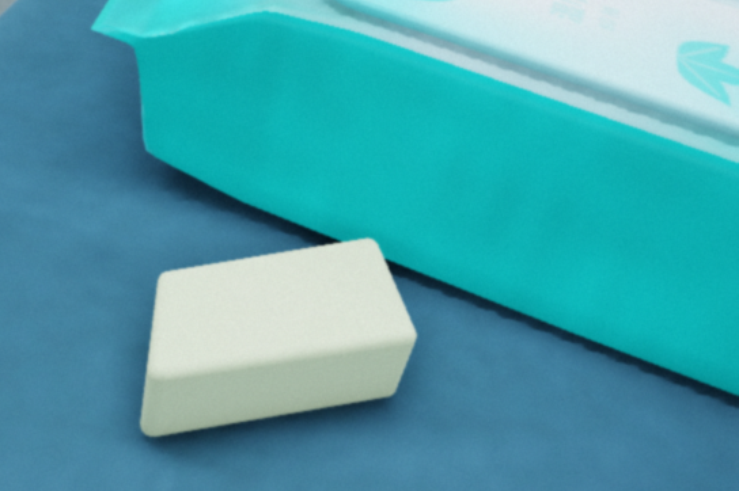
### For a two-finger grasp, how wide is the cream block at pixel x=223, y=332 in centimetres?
2.7 centimeters.

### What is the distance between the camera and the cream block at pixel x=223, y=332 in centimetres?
14.8 centimeters.

